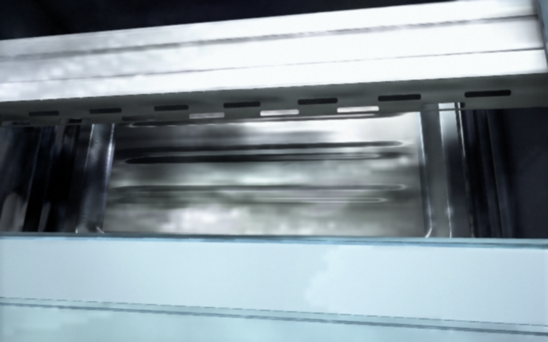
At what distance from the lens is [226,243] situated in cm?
8.1

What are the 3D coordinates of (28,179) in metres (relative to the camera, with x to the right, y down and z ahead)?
(-0.133, 0.004, 0.182)

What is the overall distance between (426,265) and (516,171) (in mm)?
96

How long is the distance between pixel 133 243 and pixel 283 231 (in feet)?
0.36

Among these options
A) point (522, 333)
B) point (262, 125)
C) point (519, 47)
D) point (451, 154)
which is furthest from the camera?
point (262, 125)

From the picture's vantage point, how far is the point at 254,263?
78 millimetres

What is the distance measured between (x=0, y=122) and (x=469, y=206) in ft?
0.71

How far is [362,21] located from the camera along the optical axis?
4.48 inches

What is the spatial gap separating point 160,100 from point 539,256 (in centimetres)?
11.5

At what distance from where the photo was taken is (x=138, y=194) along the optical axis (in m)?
0.20

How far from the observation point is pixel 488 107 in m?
0.10

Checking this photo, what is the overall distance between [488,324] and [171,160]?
0.590 feet

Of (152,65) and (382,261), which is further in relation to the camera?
(152,65)

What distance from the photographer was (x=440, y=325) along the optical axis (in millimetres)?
69

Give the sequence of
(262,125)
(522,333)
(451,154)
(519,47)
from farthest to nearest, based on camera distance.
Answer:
1. (262,125)
2. (451,154)
3. (519,47)
4. (522,333)

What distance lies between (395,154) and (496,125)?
0.164 feet

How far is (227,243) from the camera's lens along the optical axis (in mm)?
80

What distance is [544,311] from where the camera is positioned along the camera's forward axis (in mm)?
67

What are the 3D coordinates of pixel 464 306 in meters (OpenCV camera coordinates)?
(0.040, 0.028, 0.069)

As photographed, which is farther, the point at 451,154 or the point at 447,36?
the point at 451,154

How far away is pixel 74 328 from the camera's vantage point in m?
0.08

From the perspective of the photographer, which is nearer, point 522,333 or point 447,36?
point 522,333

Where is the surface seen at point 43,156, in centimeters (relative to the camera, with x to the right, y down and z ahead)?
(-13.3, -0.8, 19.4)
